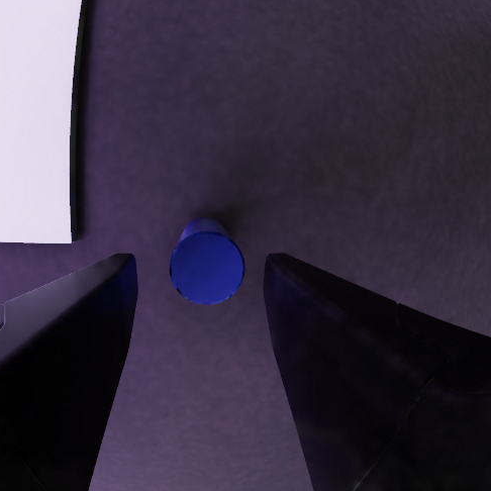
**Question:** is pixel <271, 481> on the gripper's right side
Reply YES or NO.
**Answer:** YES

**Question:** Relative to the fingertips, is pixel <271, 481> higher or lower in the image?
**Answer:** Lower

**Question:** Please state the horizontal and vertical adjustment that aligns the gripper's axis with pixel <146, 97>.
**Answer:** Left 20 millimeters, then up 43 millimeters

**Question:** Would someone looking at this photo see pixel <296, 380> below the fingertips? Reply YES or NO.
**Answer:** YES

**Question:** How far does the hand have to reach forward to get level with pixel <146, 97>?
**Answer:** Approx. 56 millimeters

